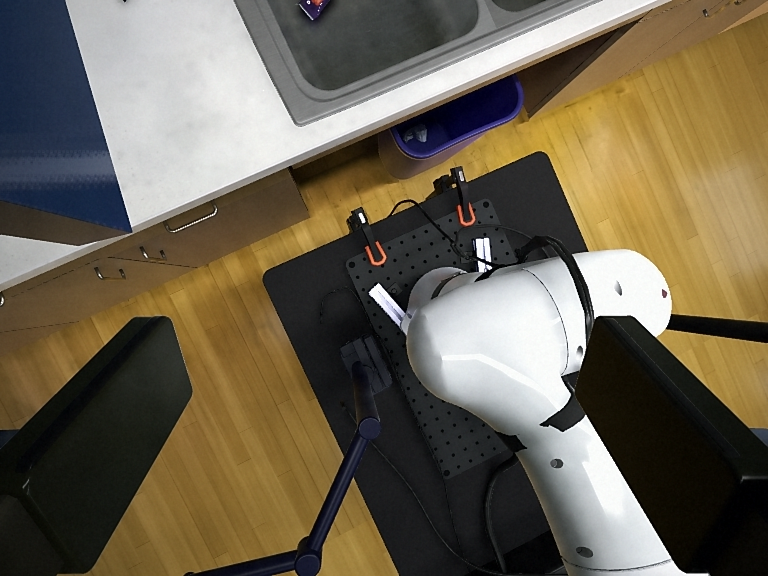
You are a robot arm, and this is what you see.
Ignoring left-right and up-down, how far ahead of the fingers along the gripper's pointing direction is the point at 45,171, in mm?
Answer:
Estimated 24mm.
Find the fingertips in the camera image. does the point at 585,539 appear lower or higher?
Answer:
In the camera image, the point at 585,539 appears lower than the fingertips.
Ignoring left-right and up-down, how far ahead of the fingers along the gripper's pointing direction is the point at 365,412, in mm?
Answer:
Estimated 239mm.
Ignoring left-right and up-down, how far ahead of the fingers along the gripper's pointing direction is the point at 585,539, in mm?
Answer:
Estimated 101mm.
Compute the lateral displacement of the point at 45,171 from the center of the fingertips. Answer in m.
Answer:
0.087m to the left, roughly.
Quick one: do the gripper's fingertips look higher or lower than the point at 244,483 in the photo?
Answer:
In the photo, the gripper's fingertips appear higher than the point at 244,483.
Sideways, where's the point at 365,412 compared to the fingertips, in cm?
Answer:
2.0cm to the left or so.
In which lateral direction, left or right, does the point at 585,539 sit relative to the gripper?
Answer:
Pretty sure it's right.
